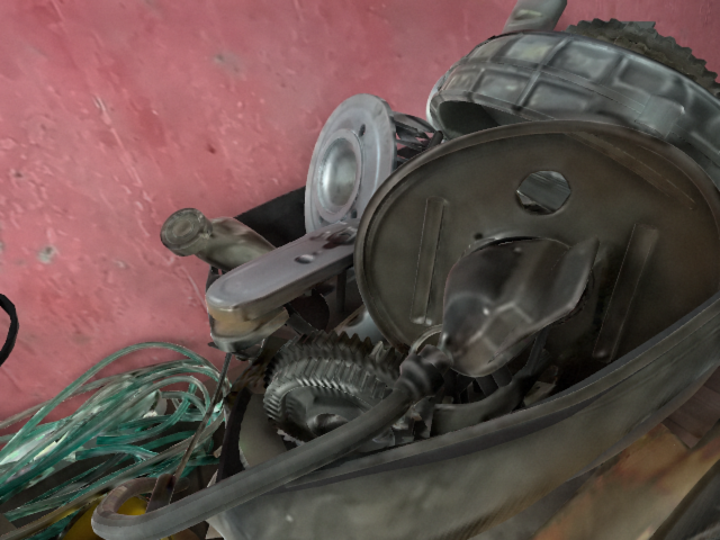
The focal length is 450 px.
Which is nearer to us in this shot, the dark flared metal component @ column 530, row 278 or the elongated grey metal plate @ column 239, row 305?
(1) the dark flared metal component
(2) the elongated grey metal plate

(1)

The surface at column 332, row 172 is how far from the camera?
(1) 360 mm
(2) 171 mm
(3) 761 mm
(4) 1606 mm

(1)

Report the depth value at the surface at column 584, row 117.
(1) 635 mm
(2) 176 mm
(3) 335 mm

(2)

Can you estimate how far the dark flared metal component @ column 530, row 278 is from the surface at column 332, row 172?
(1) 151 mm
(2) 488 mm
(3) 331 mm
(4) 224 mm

(4)

